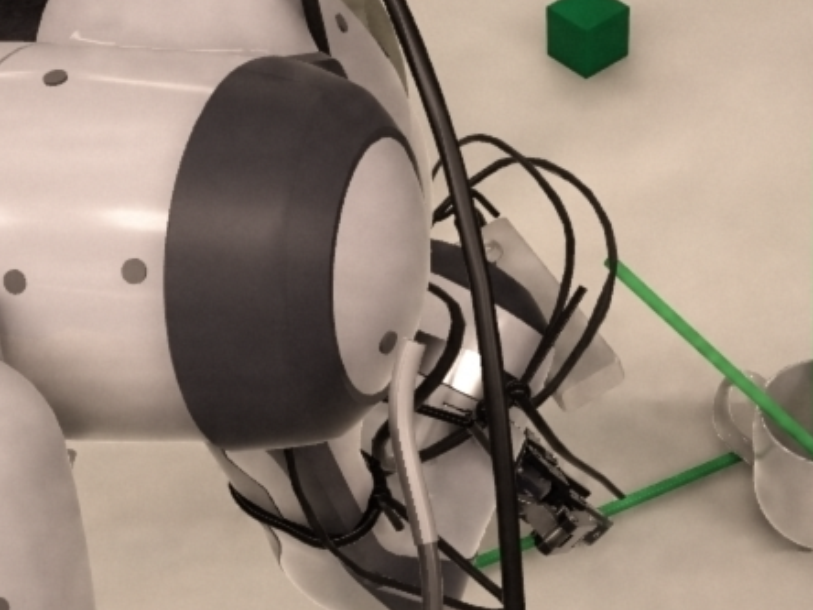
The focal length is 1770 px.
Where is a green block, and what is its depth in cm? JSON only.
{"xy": [594, 13], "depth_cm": 144.5}
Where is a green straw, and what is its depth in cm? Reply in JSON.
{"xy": [641, 495], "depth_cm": 113.6}
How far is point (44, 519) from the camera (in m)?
0.414
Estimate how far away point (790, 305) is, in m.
1.258
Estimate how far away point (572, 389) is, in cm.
94.2
